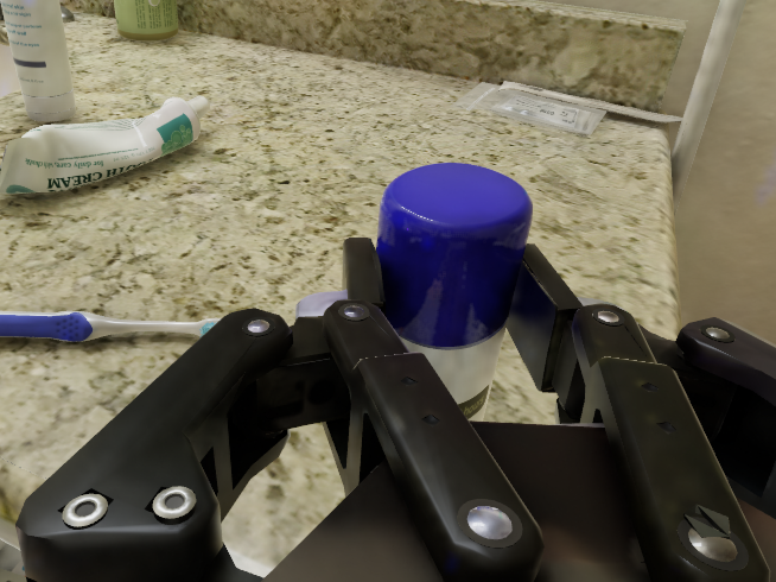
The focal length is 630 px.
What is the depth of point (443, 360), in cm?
15.5
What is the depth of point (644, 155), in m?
0.501
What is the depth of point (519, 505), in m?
0.074
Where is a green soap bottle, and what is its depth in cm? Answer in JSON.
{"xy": [137, 12], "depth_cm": 68.0}
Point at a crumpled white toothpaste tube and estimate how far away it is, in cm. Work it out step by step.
Location: (97, 151)
Edge pixels: (0, 169), (200, 125)
Span in the image = √((200 − 0)² + (169 − 125)²) = 205 px
Physical span ≈ 13.7 cm
Distance from the camera = focal length × physical span ÷ span in the image = 630 × 13.7 ÷ 205 = 42.1 cm
